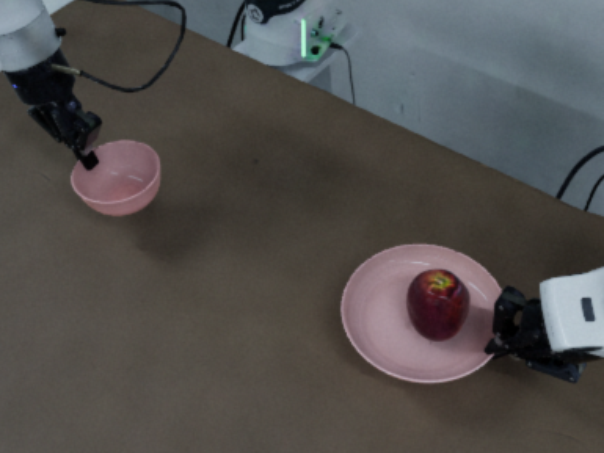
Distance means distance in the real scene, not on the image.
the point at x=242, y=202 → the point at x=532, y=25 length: 921 mm
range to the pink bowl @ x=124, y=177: 1082 mm
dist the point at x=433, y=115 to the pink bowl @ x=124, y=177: 1188 mm
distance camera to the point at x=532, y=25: 1670 mm
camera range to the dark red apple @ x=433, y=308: 813 mm
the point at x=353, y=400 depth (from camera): 884 mm
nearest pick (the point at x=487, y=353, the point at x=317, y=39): The point at x=487, y=353
